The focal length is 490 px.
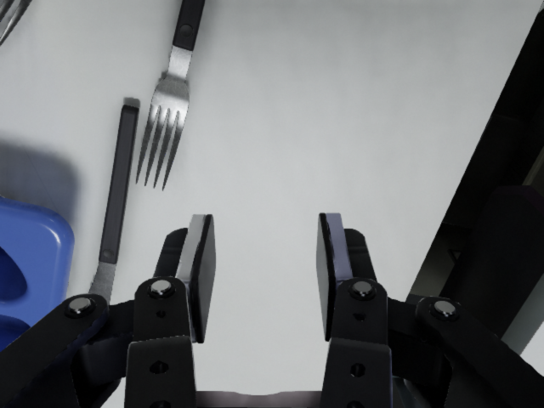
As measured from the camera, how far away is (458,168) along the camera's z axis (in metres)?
0.318

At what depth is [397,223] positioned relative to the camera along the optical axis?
336mm

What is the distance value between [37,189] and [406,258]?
0.823 feet

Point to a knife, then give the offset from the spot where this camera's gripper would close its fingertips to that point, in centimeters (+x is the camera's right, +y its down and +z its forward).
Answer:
(119, 177), offset (-9.0, -2.7, 13.2)

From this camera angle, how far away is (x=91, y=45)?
268 millimetres

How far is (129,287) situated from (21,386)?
263 millimetres

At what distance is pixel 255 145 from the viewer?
30.2 centimetres

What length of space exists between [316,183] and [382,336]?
21.4 centimetres

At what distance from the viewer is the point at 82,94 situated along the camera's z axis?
0.281 metres

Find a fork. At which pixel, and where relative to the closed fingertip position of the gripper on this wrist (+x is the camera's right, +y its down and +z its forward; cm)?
(169, 91), offset (-5.6, -7.5, 11.4)

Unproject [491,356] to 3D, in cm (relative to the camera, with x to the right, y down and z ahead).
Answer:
(4.5, 3.1, 10.2)

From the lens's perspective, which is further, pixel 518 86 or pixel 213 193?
pixel 518 86

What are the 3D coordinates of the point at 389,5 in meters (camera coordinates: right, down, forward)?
(0.064, -0.107, 0.266)

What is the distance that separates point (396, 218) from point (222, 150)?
0.126m

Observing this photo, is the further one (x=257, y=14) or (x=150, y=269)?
(x=150, y=269)

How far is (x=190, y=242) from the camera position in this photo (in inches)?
5.58

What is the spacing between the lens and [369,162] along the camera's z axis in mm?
312

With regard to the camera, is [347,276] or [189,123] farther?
[189,123]

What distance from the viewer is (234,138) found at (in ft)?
0.982
